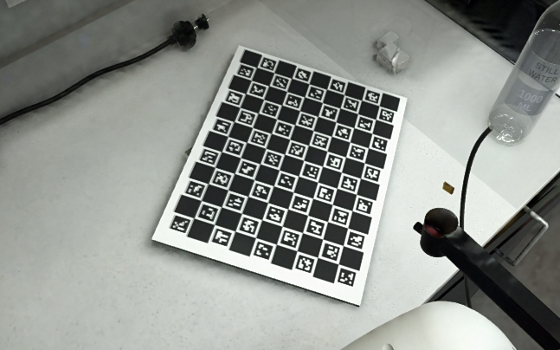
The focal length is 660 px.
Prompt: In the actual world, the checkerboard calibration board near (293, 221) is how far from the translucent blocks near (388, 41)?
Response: About 400 mm

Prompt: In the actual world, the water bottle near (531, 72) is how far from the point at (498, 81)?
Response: About 213 mm

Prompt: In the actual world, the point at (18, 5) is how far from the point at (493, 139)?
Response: About 740 mm

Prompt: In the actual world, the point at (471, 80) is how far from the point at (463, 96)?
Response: About 43 mm

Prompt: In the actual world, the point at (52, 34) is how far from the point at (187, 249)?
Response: About 382 mm

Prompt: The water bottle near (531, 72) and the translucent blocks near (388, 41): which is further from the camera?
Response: The translucent blocks

